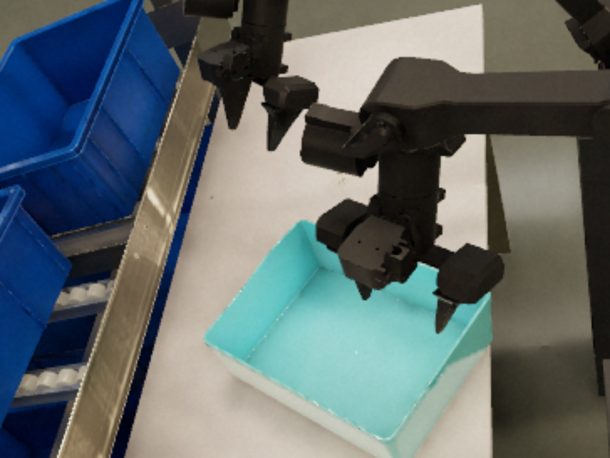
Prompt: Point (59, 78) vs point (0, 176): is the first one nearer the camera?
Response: No.

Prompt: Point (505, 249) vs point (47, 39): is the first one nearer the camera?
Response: No.

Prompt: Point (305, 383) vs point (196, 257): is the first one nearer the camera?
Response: Yes.

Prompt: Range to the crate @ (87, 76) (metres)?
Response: 1.49 m.

